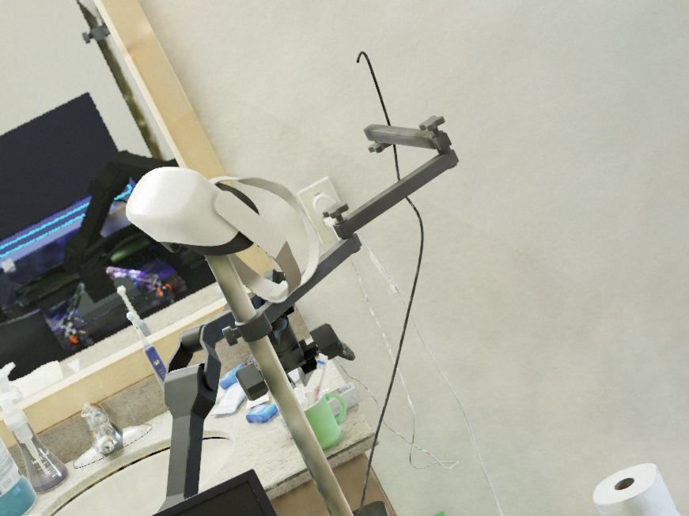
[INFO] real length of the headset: 0.3 m
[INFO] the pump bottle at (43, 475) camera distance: 4.4 m
